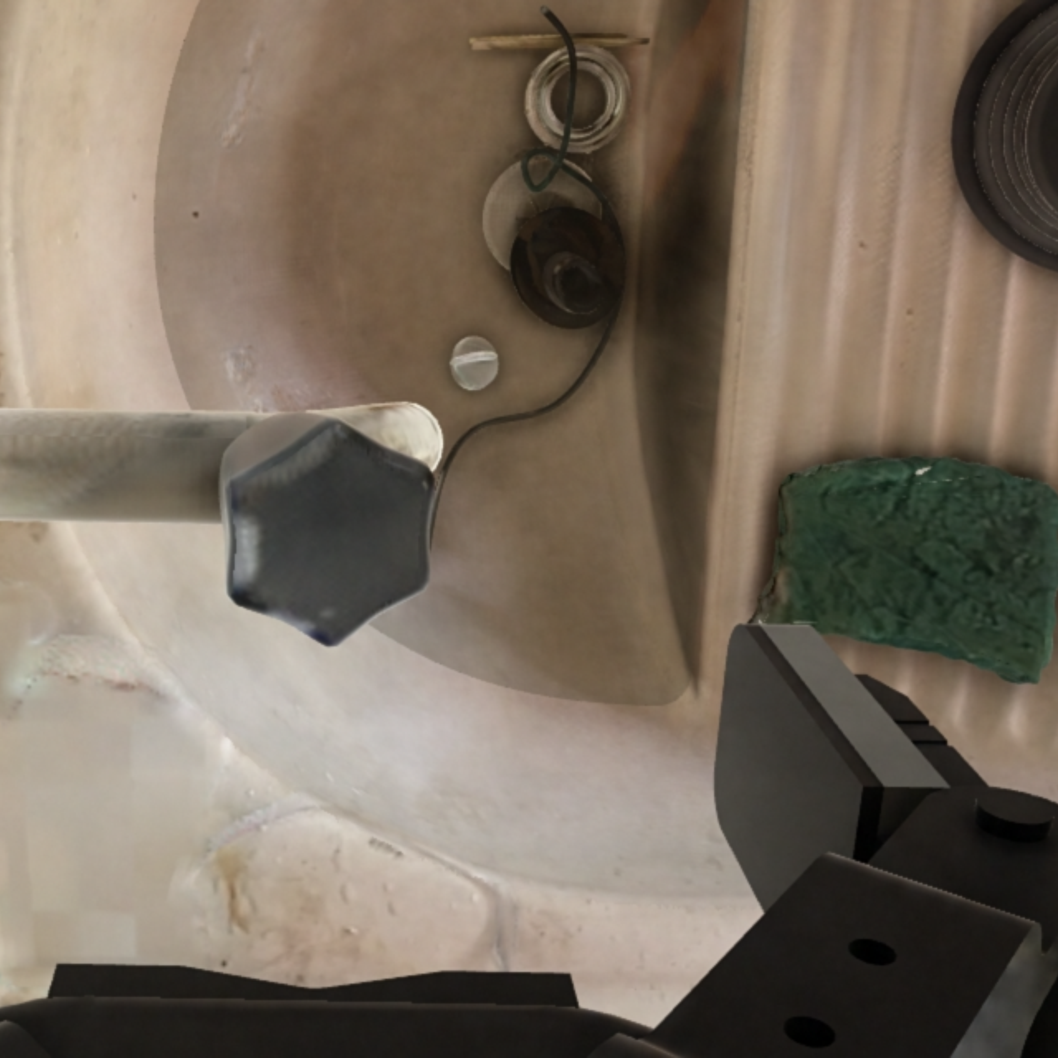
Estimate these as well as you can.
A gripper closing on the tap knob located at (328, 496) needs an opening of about 0.028 meters.
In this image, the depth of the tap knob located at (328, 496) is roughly 0.197 meters.
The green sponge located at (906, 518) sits 0.584 meters from the camera.
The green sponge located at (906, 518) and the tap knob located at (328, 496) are 0.452 meters apart.
